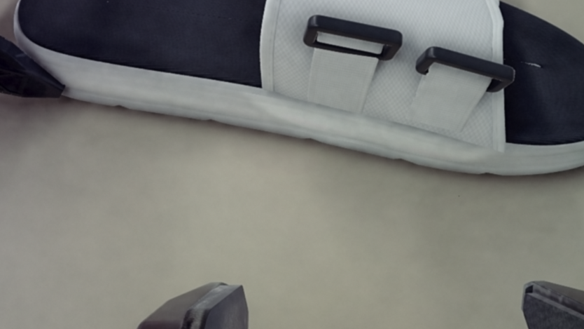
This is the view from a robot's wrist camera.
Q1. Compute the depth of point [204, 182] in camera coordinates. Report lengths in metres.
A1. 0.231 metres

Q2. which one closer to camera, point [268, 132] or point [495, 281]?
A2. point [495, 281]

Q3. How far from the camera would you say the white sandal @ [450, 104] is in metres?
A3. 0.213 metres

